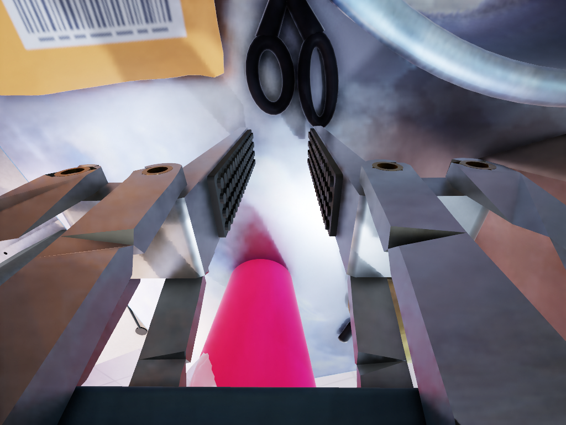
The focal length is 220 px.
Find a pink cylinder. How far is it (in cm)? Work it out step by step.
Position in the image: (263, 311)
Endpoints: (205, 341), (301, 319)
Size in the image = √((301 - 205)² + (341 - 319)²) = 98 px
Physical size ≈ 6.0 cm
Depth = focal length · physical size / size in the image = 220 · 6.0 / 98 = 13.5 cm
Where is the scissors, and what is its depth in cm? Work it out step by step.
Position in the image: (316, 37)
Endpoints: (245, 63), (337, 63)
Size in the image = 337 - 245 = 92 px
Physical size ≈ 4.9 cm
Depth = focal length · physical size / size in the image = 220 · 4.9 / 92 = 11.7 cm
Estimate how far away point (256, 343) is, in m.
0.115
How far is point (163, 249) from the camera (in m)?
0.052
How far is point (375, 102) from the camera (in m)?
0.138
